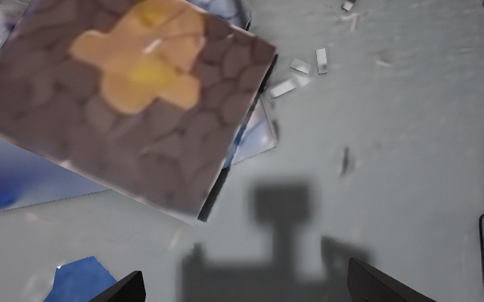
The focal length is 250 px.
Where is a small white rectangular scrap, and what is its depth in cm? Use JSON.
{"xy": [321, 59], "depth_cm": 18.8}
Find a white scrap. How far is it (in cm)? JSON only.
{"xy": [286, 85], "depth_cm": 18.8}
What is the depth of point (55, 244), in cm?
19.2
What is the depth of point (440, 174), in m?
0.180
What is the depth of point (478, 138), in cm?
18.1
